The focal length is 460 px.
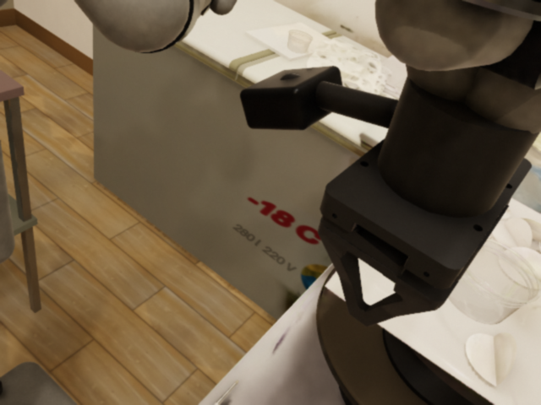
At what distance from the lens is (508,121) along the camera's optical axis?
0.168 m

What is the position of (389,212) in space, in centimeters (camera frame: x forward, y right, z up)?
(19.6, 5.0, -0.4)

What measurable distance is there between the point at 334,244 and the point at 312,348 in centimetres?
48.2

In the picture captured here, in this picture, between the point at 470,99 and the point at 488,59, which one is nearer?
the point at 488,59

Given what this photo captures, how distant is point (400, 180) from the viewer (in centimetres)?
20.1

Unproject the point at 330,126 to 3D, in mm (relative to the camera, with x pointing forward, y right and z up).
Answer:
(1148, 148, 190)

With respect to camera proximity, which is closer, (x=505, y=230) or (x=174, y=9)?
(x=174, y=9)

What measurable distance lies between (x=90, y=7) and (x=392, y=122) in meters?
0.271

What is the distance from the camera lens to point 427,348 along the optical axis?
38.2 cm

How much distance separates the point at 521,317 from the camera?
0.435 metres

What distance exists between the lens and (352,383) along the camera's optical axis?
1.618 feet

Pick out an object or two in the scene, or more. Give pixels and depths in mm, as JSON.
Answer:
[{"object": "cup", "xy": [300, 40], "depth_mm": 1345}, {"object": "white folded disc", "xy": [497, 358], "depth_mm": 383}]

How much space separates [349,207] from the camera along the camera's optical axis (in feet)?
0.640

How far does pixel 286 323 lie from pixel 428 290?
50.6 centimetres

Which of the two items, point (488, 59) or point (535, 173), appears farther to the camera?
point (535, 173)

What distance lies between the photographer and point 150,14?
0.352 metres

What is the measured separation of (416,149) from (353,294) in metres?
0.102

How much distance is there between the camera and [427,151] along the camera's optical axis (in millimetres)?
185
